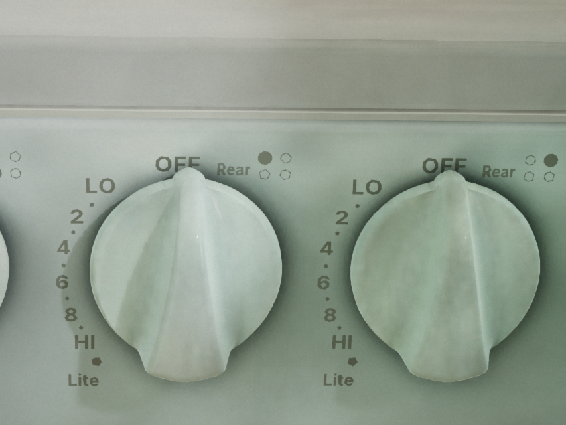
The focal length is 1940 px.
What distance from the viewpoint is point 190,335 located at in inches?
19.70

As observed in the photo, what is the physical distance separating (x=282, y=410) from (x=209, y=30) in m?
0.113

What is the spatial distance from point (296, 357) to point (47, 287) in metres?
0.071

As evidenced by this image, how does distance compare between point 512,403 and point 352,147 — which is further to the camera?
point 512,403

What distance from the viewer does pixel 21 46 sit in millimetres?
496

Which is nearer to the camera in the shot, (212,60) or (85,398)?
(212,60)

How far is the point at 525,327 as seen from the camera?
0.538 m

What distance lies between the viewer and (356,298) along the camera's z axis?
51.9 centimetres

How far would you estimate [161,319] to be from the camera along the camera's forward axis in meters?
0.499

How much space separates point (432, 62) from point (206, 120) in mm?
61

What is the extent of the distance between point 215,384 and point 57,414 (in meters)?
0.045

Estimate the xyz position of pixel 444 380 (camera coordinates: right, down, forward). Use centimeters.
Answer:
(4.3, 4.5, 51.5)

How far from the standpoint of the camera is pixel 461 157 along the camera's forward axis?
515 millimetres

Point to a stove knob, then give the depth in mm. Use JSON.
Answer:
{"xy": [194, 295], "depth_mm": 495}

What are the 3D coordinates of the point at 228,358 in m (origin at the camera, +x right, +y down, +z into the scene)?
(-0.015, 0.040, 0.536)

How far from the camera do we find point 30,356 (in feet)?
1.744

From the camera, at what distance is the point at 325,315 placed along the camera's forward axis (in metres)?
0.532
